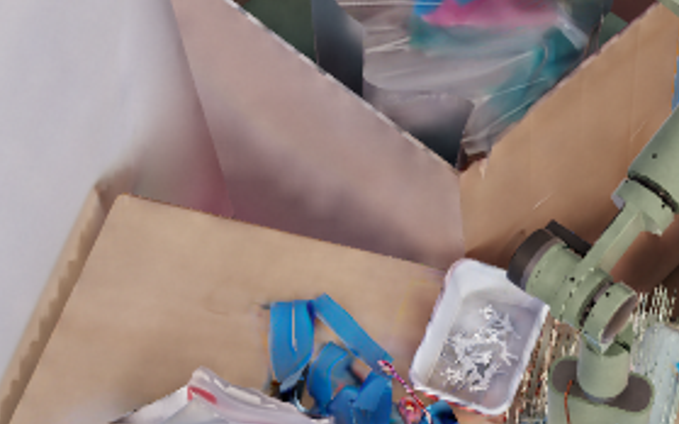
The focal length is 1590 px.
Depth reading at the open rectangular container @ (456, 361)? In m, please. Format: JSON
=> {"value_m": 1.76}
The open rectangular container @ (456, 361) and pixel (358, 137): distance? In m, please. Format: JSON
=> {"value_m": 0.27}
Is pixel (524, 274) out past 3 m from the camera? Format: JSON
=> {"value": false}
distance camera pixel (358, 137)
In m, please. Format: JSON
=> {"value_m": 1.80}
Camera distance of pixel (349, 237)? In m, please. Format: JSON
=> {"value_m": 2.06}
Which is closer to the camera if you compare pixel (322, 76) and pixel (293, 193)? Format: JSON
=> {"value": "pixel (322, 76)"}
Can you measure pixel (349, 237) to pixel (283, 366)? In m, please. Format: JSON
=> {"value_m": 0.32}
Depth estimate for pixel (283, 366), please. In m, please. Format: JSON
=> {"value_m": 1.78}
